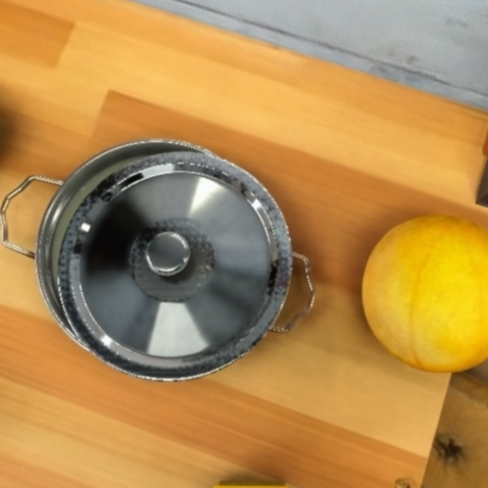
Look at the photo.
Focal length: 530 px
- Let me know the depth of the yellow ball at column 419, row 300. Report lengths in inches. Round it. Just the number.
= 8
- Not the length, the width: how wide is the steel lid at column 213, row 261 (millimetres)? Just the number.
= 99
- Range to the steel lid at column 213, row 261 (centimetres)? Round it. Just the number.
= 22
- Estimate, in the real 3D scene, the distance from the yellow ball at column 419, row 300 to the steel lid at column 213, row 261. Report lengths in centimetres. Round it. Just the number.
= 8
